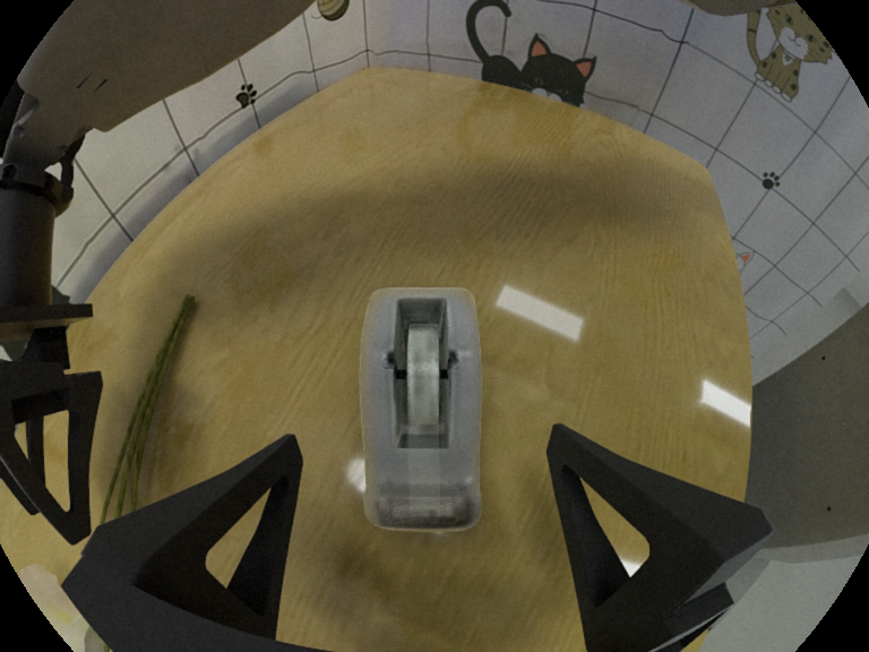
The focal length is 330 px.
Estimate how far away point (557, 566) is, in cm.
13.4
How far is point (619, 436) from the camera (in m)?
0.169
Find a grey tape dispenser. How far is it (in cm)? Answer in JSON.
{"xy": [431, 367], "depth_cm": 12.5}
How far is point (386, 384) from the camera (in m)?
0.136
